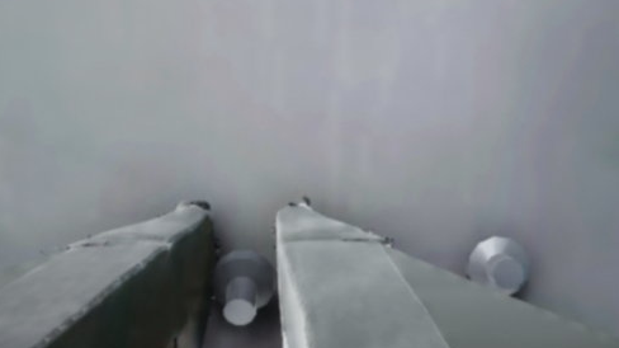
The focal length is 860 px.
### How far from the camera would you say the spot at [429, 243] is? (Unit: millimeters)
118

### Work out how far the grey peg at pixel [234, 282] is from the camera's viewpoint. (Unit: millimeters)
110

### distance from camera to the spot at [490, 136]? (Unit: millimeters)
118

